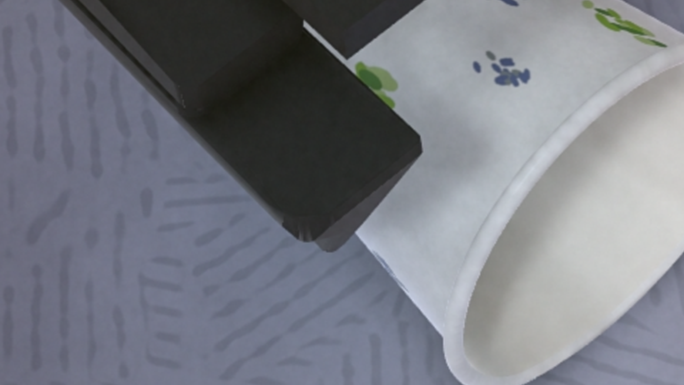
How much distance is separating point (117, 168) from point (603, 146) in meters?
0.096

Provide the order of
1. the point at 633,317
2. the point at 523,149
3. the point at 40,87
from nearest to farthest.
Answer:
the point at 523,149 → the point at 633,317 → the point at 40,87

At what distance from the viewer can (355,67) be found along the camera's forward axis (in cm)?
30.1

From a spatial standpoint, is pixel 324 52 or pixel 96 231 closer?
pixel 324 52

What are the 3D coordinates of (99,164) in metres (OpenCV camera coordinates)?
(-0.049, -0.006, 0.353)

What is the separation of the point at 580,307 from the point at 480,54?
0.065 metres

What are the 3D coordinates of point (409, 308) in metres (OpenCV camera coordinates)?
(0.013, 0.022, 0.336)

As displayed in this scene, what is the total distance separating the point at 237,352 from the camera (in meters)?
0.333

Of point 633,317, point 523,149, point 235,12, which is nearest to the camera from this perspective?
point 235,12

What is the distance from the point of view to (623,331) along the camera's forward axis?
332 mm

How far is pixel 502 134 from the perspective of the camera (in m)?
0.282

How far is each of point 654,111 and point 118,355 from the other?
11.1cm

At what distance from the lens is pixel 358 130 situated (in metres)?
0.222

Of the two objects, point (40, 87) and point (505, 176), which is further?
point (40, 87)

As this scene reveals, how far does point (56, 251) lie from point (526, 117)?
4.29 inches

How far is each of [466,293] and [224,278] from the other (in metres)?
0.072

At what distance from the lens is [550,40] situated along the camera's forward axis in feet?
0.947

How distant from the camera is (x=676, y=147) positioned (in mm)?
333

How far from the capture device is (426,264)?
293mm

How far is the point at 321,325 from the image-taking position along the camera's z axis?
335 millimetres

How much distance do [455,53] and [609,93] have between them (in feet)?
0.096

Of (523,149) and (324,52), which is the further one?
(523,149)

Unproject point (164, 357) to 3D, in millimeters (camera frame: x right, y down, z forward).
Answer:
(-34, 31, 334)
